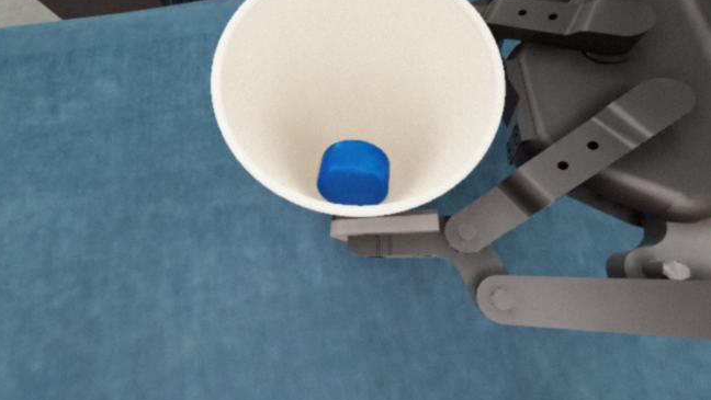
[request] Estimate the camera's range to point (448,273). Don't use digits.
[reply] one hundred eighty-one millimetres
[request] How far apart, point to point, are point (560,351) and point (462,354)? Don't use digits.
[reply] sixty-three millimetres
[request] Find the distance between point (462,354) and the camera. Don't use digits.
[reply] one hundred seventy-two millimetres
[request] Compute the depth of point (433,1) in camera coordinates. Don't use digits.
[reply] eighty millimetres
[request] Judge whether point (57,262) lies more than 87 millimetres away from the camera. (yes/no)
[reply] yes
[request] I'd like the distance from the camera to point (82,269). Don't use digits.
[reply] one hundred seventy-eight millimetres
